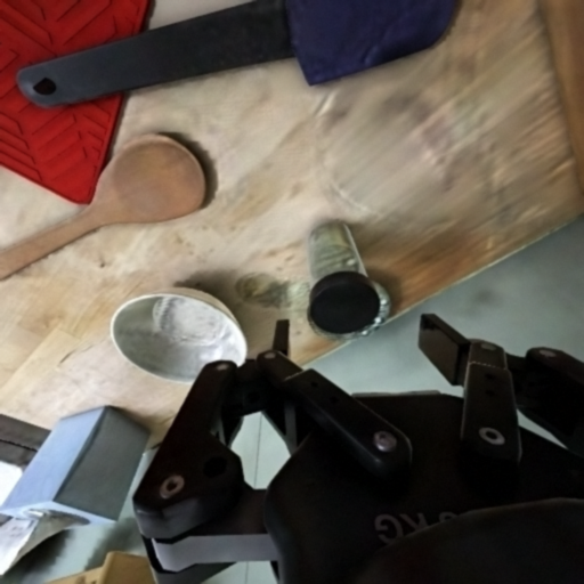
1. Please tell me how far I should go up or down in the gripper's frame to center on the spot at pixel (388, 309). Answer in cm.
down by 4.6
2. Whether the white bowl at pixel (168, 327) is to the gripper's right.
No.
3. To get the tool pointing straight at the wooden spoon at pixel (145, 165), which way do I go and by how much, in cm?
left by 15.9, up by 10.0
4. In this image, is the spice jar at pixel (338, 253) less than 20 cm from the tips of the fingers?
Yes.
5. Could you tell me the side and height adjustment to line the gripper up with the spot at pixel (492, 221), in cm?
right by 16.3, up by 5.2
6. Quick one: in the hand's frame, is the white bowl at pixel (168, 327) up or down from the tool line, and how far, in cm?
down by 7.9
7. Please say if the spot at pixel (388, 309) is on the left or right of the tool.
right
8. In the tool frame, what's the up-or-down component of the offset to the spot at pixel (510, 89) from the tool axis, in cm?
up by 15.2
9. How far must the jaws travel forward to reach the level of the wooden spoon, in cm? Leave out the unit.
10.3
